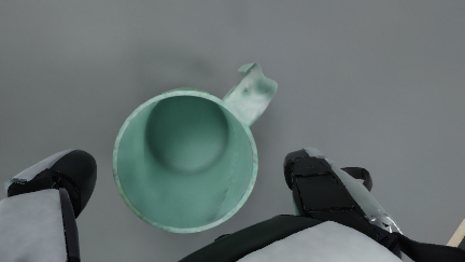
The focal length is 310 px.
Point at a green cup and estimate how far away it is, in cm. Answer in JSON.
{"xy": [193, 180], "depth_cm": 26.1}
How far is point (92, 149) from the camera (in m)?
0.28
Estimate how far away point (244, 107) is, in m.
0.18
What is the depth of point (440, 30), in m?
0.27
